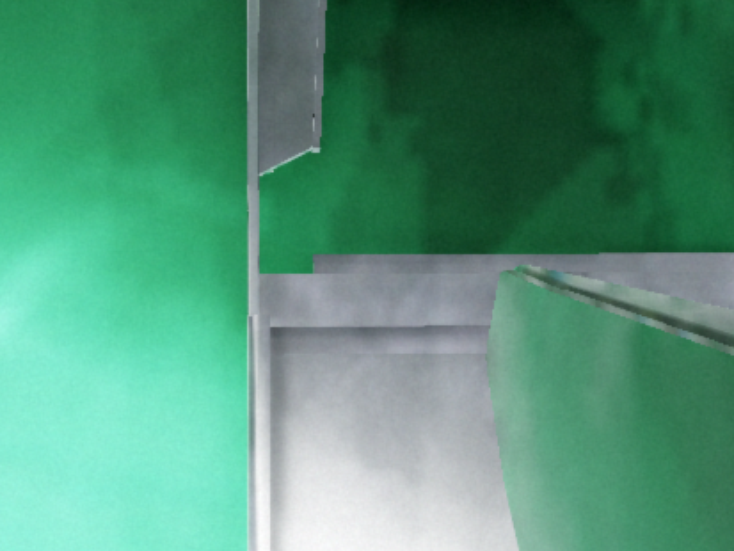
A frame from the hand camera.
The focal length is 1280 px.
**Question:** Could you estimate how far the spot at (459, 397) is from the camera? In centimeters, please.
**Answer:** 14.6 centimeters or so.

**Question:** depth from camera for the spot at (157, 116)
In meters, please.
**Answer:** The camera is 0.191 meters from the spot at (157, 116).

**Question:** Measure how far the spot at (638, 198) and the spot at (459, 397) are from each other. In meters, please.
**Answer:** They're about 0.061 meters apart.

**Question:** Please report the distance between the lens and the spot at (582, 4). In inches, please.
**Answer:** 7.9 inches, roughly.

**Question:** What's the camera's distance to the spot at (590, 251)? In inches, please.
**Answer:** 7.5 inches, roughly.

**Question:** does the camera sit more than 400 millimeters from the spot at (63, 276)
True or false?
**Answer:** false

